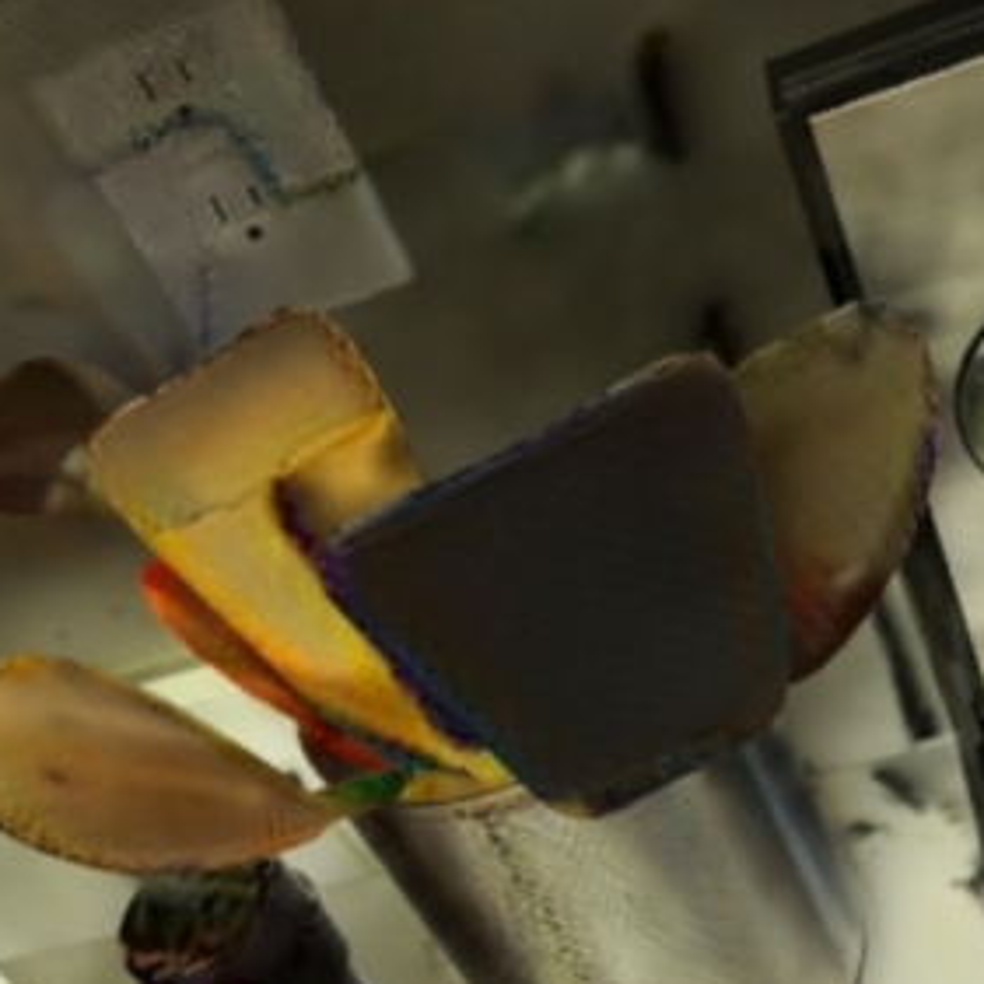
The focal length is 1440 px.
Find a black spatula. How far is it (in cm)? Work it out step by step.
Position in the image: (597, 632)
Edge pixels: (431, 693), (766, 521)
Span in pixels = √((766 − 431)² + (693 − 521)²) = 377 px
Physical span ≈ 7.4 cm
Depth = focal length × physical span / span in pixels = 1440 × 7.4 / 377 = 28.3 cm
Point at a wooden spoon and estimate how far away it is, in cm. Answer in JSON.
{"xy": [127, 761], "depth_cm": 31.8}
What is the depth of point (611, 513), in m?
0.267
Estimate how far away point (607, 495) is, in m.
0.264
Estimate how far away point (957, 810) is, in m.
0.496
